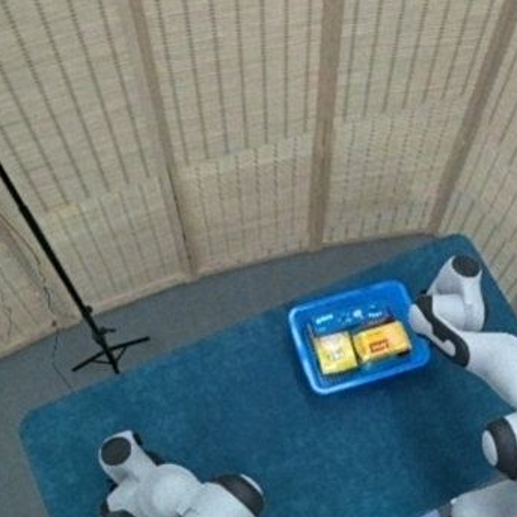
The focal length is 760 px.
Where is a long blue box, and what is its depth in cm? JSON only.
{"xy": [376, 308], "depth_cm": 214.3}
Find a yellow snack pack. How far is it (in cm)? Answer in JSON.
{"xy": [370, 350], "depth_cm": 209.5}
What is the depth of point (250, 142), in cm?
240.1
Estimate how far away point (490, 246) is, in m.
3.000
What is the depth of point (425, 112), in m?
2.509
